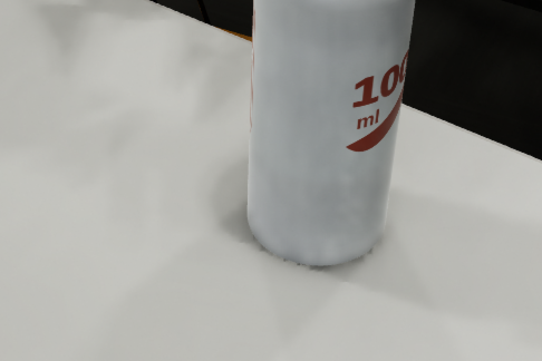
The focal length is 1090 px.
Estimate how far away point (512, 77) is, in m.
2.094
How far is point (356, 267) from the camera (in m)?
0.676
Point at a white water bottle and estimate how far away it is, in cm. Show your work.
Location: (354, 29)
Edge pixels: (250, 91), (401, 101)
Apparent size = sqrt((401 - 250)**2 + (101 - 91)**2) = 151 px
Actual size ~ 8.7 cm
Depth = focal length * actual size / apparent size = 1090 * 8.7 / 151 = 62.8 cm
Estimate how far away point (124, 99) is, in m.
0.796
